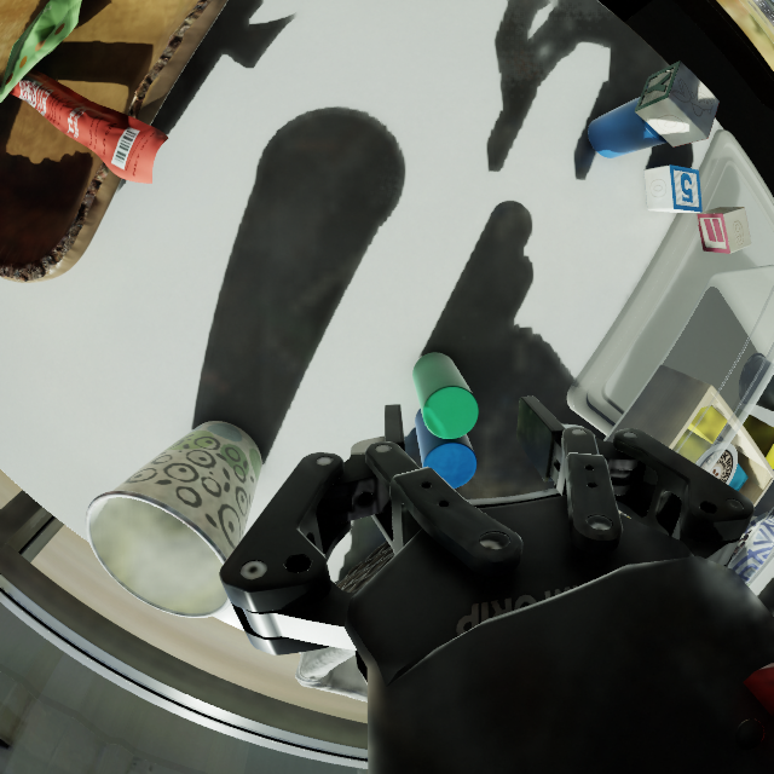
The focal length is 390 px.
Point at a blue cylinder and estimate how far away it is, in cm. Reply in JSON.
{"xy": [622, 140], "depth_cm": 16.6}
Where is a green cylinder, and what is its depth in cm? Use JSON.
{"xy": [434, 371], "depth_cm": 20.9}
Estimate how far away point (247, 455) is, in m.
0.24
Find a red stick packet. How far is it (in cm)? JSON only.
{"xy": [138, 155], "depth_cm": 14.3}
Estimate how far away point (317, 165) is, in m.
0.20
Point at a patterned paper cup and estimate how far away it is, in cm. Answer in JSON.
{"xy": [179, 530], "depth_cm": 22.3}
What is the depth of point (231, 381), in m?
0.25
